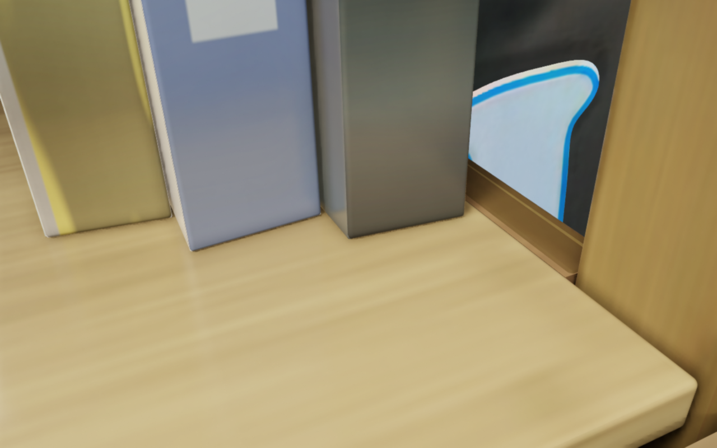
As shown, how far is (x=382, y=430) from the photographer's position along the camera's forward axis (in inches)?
4.04

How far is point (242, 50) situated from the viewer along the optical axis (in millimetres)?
133

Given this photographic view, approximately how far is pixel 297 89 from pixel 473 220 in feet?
0.177

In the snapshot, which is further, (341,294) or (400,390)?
(341,294)

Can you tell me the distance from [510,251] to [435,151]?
2.9 centimetres

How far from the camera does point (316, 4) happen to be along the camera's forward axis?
0.135m

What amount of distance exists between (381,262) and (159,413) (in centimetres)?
5.8

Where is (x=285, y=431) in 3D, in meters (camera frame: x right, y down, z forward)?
(-0.012, 0.034, 0.103)

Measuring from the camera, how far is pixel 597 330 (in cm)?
12.2

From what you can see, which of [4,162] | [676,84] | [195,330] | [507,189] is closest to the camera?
[676,84]

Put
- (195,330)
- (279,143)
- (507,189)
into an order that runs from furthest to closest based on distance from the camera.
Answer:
(507,189) → (279,143) → (195,330)

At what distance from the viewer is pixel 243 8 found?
0.130m

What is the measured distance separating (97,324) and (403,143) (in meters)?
0.075

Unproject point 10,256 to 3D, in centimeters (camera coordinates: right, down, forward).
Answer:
(-8.2, 0.8, 15.0)

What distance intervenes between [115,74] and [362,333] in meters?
0.080

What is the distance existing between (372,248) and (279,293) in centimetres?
2.6

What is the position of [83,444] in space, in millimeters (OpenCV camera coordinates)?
(-44, 35, 102)

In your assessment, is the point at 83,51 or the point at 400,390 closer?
the point at 400,390

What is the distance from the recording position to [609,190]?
0.122 meters

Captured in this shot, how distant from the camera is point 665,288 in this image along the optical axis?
115mm

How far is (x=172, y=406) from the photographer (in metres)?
0.108

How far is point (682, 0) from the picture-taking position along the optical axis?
0.098 m

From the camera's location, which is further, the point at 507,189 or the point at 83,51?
the point at 507,189
